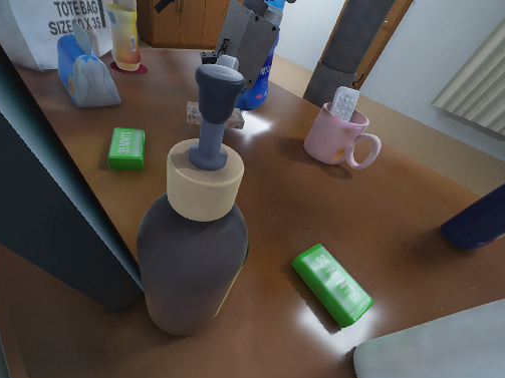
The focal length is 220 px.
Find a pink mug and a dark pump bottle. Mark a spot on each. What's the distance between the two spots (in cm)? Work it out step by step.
Pink mug: pixel (342, 135), depth ≈ 42.4 cm
Dark pump bottle: pixel (184, 259), depth ≈ 11.3 cm
Offset in the image plane ≈ 29.0 cm
Depth offset = 42.4 − 11.3 = 31.1 cm
Straight-line distance = √(offset in the image plane² + depth offset²) = √(29.0² + 31.1²) = 42.5 cm
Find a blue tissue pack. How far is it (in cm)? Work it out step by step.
Pixel: (74, 66)
Edge pixels: (61, 36), (102, 106)
Apparent size = √((102 − 61)² + (106 − 36)²) = 81 px
Real size ≈ 15.2 cm
Depth = focal length × real size ÷ apparent size = 220 × 15.2 ÷ 81 = 41.3 cm
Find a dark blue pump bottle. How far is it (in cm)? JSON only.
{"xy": [502, 206], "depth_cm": 31.4}
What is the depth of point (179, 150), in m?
0.102
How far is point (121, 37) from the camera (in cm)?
52.7
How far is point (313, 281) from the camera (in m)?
0.249
